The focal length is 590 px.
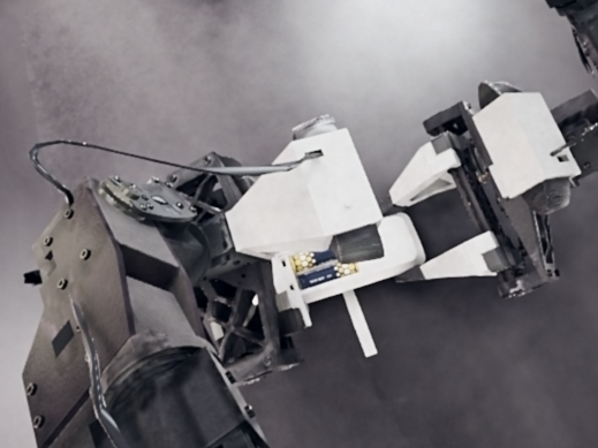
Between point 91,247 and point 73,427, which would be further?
point 91,247

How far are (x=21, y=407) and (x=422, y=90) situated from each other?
442 mm

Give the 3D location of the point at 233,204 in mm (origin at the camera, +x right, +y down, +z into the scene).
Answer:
(-41, -13, 373)

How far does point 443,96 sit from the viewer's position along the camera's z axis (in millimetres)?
557

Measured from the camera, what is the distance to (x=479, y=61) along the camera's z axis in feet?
1.87

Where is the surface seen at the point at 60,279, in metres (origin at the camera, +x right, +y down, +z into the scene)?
(-0.100, 0.023, 0.250)

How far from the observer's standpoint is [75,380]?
0.706 ft

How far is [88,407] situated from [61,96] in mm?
433

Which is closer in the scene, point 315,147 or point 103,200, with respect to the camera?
point 103,200

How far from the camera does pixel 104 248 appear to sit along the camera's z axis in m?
0.24

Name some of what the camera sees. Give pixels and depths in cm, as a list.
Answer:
- white strip (363,331): 48.4 cm

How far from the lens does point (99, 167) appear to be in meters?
0.54

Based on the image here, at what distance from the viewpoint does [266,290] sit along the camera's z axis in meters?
0.36

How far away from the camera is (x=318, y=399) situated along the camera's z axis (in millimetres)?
467

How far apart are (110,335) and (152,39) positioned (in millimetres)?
445

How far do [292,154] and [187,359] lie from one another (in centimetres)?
14.4

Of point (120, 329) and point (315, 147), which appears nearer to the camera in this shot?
point (120, 329)

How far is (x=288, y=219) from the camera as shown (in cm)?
31.4
